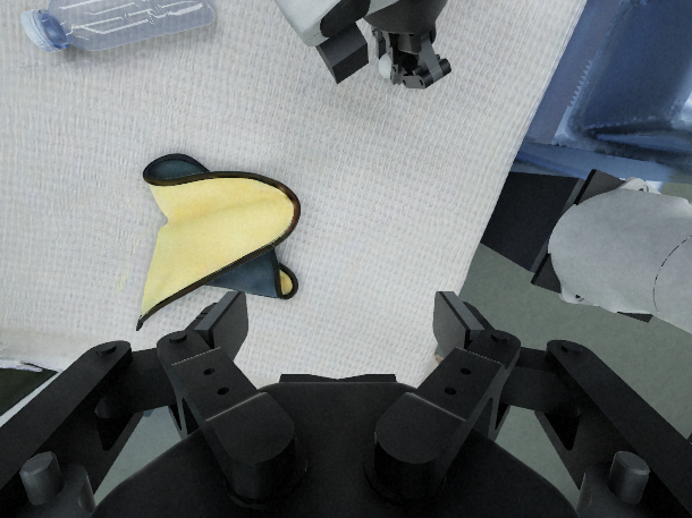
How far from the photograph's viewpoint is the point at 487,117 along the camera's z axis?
400 millimetres

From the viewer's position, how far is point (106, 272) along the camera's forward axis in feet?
1.443

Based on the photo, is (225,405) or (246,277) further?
(246,277)

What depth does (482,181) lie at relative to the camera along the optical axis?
1.392ft

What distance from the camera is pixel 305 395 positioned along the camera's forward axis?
0.258 ft

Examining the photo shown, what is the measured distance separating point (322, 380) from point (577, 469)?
0.067 meters

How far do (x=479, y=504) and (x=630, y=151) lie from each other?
65.7 centimetres

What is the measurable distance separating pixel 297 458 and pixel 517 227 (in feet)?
1.816

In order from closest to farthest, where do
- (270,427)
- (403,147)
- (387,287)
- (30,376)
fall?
(270,427), (403,147), (387,287), (30,376)

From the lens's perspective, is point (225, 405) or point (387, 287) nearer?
point (225, 405)

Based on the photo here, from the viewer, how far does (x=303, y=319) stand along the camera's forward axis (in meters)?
0.472

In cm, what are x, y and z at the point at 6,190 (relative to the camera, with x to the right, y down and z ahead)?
(-42.5, -8.6, 40.1)

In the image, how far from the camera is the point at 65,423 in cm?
7.0

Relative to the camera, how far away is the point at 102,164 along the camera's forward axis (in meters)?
0.396

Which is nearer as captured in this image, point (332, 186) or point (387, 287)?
point (332, 186)

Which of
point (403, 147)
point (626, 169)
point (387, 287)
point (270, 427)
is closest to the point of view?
point (270, 427)

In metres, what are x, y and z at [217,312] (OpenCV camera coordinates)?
(-0.048, 0.020, 0.121)

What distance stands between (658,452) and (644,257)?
0.371 metres

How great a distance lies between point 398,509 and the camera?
5.3 centimetres

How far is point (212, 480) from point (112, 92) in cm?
46.4

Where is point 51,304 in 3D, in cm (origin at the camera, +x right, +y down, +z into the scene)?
(-41.0, 6.3, 44.8)

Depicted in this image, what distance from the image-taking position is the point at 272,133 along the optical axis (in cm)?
39.3

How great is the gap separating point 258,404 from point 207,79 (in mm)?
415
